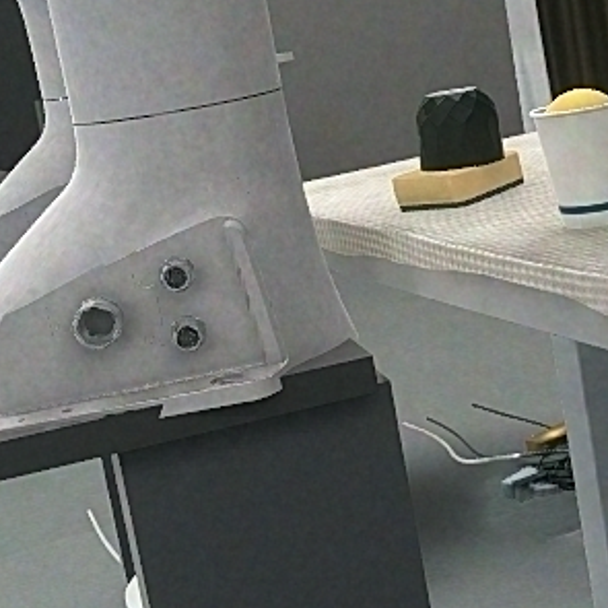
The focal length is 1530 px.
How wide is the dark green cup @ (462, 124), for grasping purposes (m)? 0.07 m
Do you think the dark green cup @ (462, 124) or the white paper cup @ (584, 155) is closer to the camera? the white paper cup
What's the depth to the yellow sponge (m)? 1.31 m
